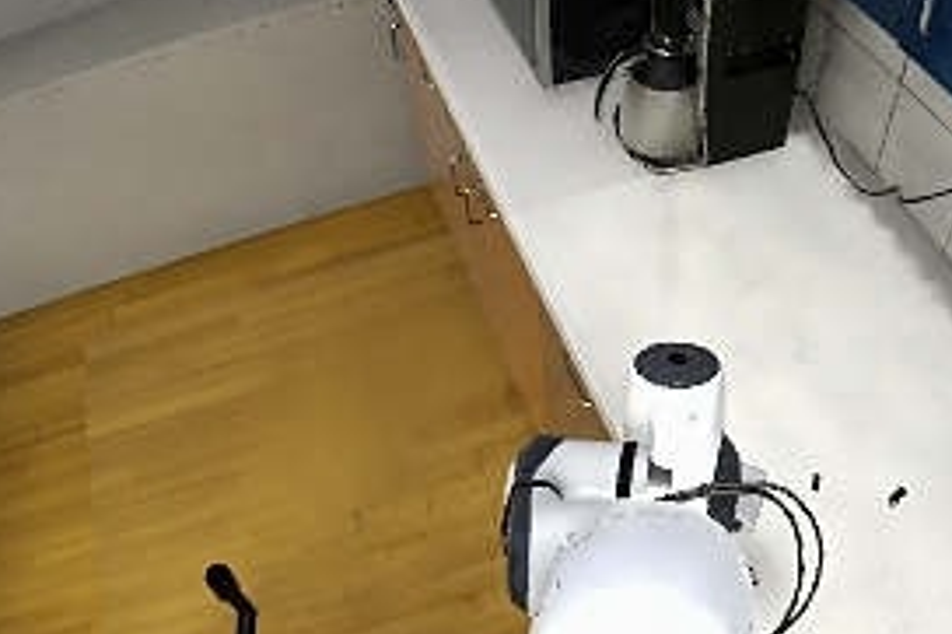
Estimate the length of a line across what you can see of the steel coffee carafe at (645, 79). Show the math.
Actual size: about 20.4 cm
Opposite edges: (645, 35), (645, 153)
Size in the image = 153 - 35 = 118 px
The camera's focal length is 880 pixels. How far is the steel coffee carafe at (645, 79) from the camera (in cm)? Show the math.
Distance from the camera = focal length * actual size / size in the image = 880 * 20.4 / 118 = 152.1 cm
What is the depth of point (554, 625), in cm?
33.3
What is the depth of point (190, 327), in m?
2.336
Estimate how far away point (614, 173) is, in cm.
149.3
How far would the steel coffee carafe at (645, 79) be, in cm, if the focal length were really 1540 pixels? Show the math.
Distance from the camera = focal length * actual size / size in the image = 1540 * 20.4 / 118 = 266.2 cm
